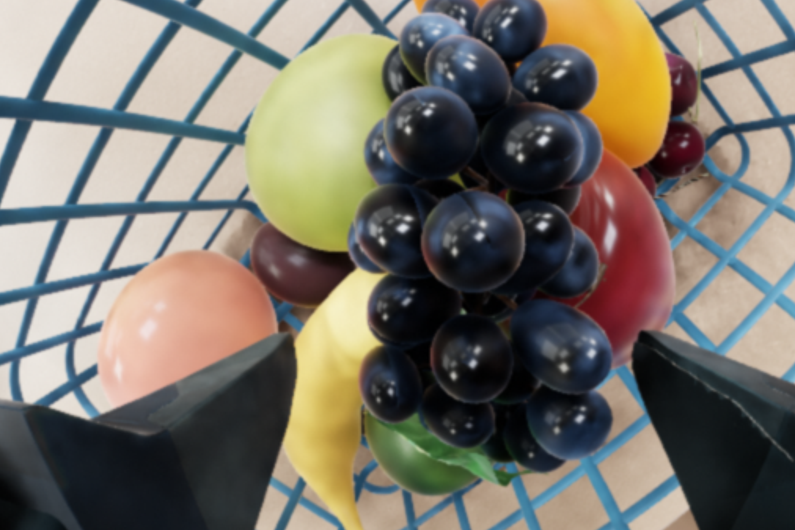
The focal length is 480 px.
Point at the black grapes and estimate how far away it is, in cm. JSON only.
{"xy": [456, 238], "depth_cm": 6.9}
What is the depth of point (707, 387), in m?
0.080
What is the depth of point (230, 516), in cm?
7.1
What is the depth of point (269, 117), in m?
0.120
